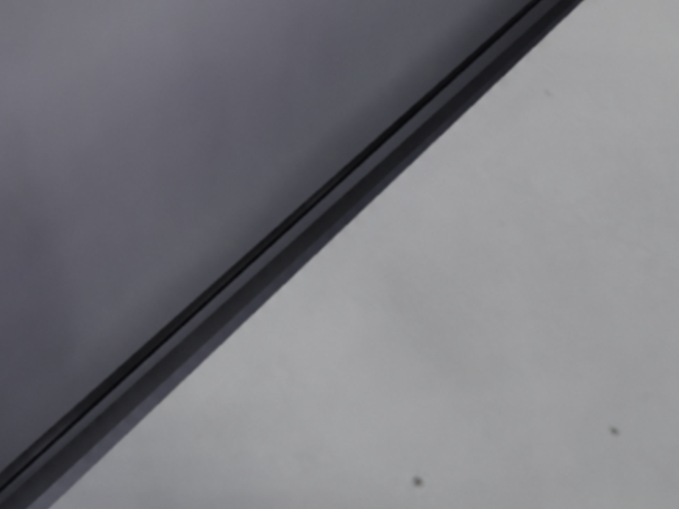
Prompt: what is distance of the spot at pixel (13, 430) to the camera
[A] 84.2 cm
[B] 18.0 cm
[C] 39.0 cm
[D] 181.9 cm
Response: [B] 18.0 cm

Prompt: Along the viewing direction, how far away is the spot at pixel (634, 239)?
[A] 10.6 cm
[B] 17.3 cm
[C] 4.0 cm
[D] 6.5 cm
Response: [B] 17.3 cm

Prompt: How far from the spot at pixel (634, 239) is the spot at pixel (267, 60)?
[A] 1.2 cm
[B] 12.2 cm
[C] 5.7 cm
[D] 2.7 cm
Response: [C] 5.7 cm

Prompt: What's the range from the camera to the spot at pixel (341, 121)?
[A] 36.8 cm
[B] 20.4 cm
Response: [B] 20.4 cm

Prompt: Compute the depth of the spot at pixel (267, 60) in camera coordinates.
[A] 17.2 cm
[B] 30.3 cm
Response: [A] 17.2 cm

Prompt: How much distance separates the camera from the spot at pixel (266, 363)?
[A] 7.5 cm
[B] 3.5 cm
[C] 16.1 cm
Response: [C] 16.1 cm

